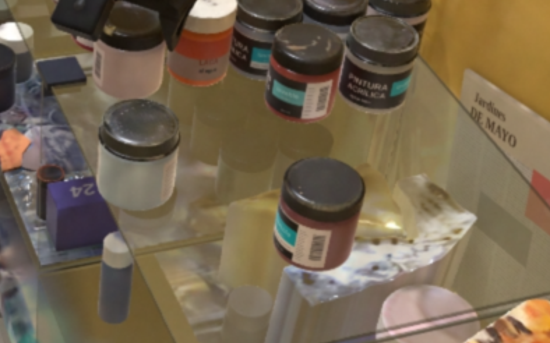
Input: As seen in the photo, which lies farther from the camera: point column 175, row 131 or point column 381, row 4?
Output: Point column 381, row 4
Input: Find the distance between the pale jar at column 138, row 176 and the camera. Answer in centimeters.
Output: Roughly 109 cm
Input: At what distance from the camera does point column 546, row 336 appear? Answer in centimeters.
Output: Roughly 105 cm
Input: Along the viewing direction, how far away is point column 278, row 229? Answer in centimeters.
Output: Roughly 109 cm
